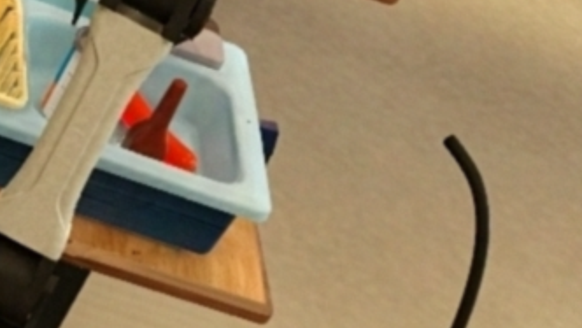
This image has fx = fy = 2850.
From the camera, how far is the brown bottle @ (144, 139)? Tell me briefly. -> 2.54 metres.
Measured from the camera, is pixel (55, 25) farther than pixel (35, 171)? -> yes
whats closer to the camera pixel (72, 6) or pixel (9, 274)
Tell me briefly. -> Pixel (9, 274) is nearer the lens.
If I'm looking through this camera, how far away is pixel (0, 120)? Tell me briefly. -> It's 2.45 metres away.
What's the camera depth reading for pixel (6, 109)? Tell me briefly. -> The depth is 2.46 metres.
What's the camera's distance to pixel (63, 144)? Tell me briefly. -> Close to 2.18 metres.
